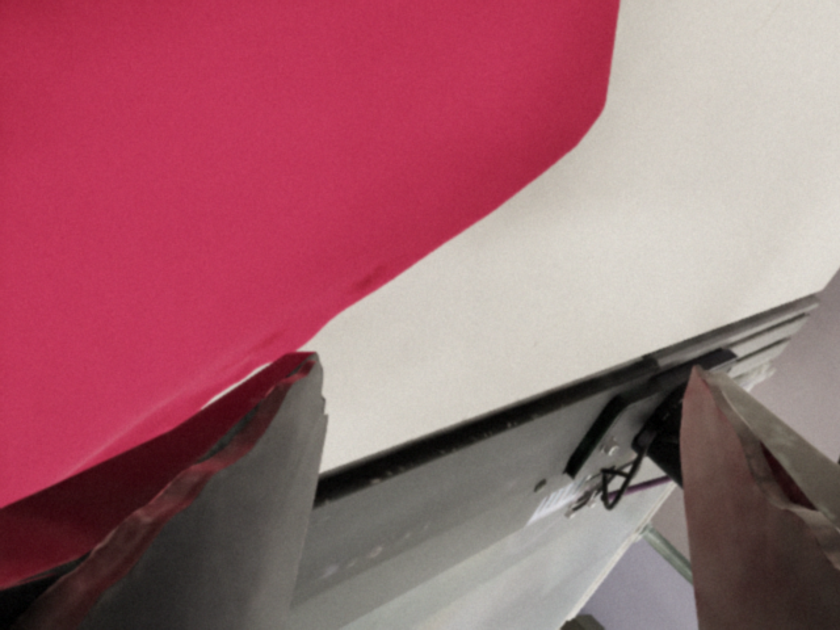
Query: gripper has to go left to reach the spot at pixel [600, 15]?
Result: No
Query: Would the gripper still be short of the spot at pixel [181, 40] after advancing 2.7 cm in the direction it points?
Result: Yes
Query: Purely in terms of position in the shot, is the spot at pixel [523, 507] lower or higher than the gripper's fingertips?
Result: Lower
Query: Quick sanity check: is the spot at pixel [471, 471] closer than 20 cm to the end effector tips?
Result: No
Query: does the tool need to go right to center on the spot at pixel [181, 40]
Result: No
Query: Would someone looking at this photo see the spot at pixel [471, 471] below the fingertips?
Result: Yes
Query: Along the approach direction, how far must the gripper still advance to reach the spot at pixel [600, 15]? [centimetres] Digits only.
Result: 15.0
